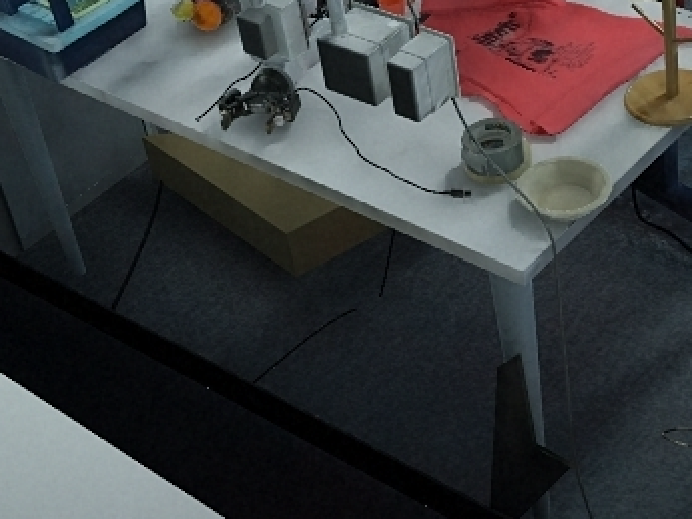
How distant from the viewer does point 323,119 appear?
9.526 feet

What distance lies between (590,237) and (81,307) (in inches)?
47.25

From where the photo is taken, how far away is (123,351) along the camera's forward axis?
3.616m

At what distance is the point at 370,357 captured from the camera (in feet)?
11.378

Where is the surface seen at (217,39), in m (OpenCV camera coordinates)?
(-0.260, -0.447, 3.176)

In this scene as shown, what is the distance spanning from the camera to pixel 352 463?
10.586 ft

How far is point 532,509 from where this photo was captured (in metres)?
3.004

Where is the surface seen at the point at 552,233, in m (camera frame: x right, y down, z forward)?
(0.336, -0.042, 2.556)

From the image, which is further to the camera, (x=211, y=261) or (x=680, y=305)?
(x=211, y=261)

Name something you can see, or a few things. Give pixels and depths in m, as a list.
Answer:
- blue toy sink [5, 25]: 3.153 m
- cream bowl [576, 183]: 2.635 m
- wooden mug tree [652, 91]: 2.781 m

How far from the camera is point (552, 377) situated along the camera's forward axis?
3332mm

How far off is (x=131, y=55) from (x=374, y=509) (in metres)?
1.040

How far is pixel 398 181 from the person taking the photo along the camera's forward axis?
2.726m

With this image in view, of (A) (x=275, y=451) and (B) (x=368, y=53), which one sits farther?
(A) (x=275, y=451)

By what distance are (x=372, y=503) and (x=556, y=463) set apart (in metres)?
0.493

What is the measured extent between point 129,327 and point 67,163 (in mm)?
591

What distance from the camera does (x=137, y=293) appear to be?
3.765m

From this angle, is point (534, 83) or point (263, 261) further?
point (263, 261)
